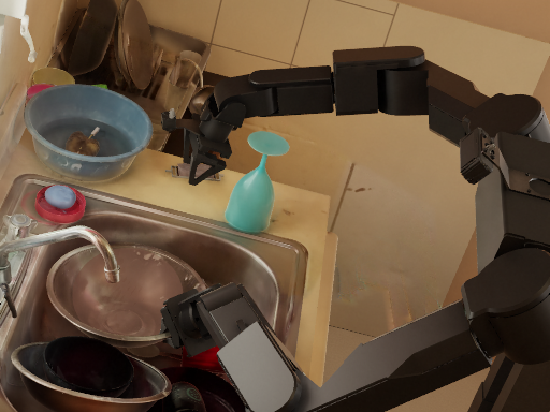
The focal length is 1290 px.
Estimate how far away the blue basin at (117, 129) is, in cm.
242.1
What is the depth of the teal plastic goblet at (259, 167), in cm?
241.4
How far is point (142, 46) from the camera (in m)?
3.04
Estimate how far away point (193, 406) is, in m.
2.11
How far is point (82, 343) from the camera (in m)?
2.14
